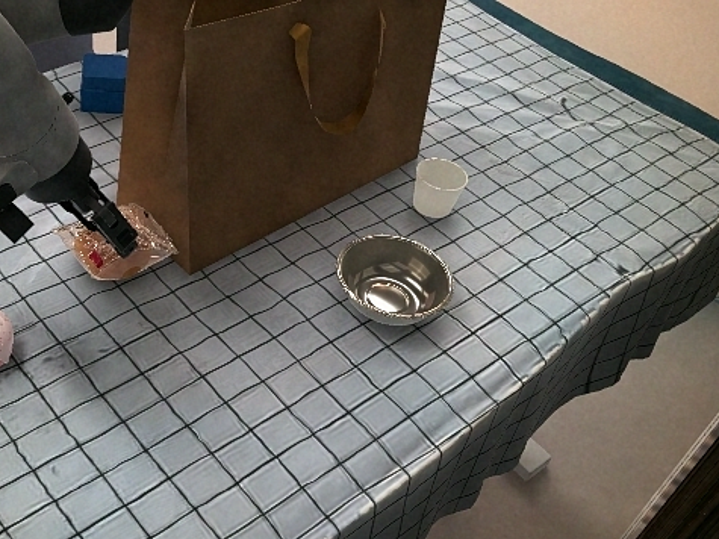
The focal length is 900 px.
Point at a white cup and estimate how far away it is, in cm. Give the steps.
Position in the image: (442, 173)
Edge pixels: (437, 217), (443, 159)
Size in pixels = √((443 - 437)² + (217 - 159)²) = 58 px
Real size ≈ 7.6 cm
Depth = focal length × real size / size in pixels = 900 × 7.6 / 58 = 117.9 cm
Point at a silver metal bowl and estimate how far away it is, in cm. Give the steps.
Position in the image: (382, 271)
Edge pixels: (337, 280), (453, 280)
Size in pixels = 453 - 337 = 116 px
Real size ≈ 13.0 cm
Depth = focal length × real size / size in pixels = 900 × 13.0 / 116 = 100.9 cm
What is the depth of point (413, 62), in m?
1.085
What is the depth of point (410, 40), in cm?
105.5
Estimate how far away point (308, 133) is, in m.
1.012
